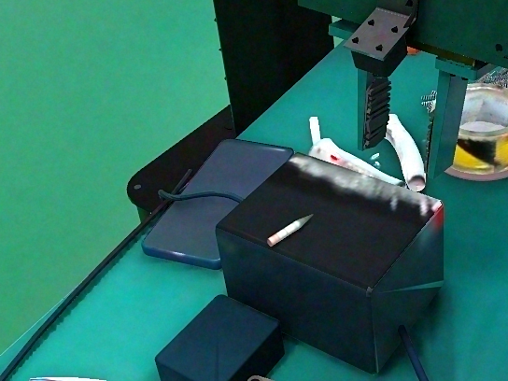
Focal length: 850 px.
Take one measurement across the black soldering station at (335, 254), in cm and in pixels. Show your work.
True span ~ 17.1 cm
Edges: (235, 207), (432, 299)
Span in the image = sqrt((432 - 235)**2 + (299 - 207)**2) = 217 px
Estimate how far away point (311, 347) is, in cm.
65.9
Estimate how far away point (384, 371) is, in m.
0.64
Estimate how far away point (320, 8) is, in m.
0.52
